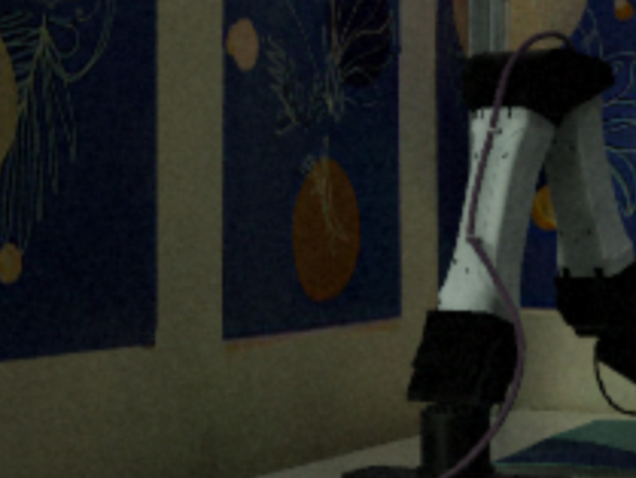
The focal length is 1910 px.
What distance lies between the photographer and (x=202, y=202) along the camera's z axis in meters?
1.938

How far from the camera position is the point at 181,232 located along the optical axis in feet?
6.245

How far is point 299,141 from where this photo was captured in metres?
2.114

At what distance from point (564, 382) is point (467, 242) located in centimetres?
81.6

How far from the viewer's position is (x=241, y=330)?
6.587ft

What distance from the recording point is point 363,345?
2252 mm

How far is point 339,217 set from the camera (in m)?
2.196

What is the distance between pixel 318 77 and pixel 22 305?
23.01 inches

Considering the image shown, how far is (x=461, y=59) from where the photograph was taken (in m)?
2.492

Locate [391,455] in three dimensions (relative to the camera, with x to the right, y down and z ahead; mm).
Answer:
(79, 232, 2062)

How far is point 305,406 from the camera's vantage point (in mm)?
2130

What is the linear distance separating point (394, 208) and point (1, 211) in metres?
0.759

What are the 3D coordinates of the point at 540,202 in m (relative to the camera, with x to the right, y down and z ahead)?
(0.294, -0.048, 2.519)

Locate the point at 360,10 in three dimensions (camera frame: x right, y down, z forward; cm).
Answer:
(5.0, -26.8, 224.0)

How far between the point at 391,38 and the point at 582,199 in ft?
1.789

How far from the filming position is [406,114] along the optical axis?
92.49 inches
